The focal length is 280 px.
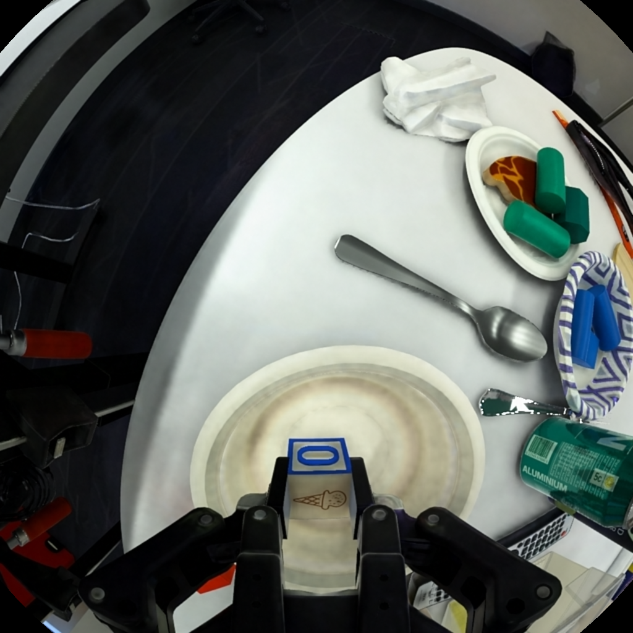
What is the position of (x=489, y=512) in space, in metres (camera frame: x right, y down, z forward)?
(0.156, 0.176, 0.178)

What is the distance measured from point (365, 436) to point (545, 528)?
9.42 inches

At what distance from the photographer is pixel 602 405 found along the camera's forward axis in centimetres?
15.2

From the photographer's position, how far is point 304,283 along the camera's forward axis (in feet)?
0.602

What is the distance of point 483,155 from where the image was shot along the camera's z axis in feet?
0.615

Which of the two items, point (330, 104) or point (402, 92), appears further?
point (330, 104)

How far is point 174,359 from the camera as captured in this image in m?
0.176

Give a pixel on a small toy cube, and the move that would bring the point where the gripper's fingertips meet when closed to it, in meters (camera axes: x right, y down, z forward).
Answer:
(312, 483), offset (-0.003, -0.002, -0.016)

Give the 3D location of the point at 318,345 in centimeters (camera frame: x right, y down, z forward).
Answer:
(0.1, 1.9, 18.1)

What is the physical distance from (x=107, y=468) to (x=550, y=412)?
1406 mm

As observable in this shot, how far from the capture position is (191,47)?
3.286 feet

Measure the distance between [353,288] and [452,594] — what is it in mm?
173

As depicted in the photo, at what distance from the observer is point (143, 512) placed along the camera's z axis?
166 millimetres

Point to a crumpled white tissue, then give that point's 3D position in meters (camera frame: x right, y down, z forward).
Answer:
(439,109), at (0.107, -0.180, 0.184)

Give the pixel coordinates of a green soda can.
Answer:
(588, 451)

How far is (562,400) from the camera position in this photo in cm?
18.7

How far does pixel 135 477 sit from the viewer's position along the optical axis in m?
0.168

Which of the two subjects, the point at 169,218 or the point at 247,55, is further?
the point at 247,55

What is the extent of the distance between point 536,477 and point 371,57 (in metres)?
1.731

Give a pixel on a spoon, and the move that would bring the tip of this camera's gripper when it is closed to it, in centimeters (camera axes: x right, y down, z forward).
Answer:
(523,339), offset (15.7, -5.8, 5.0)

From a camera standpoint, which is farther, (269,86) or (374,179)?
(269,86)
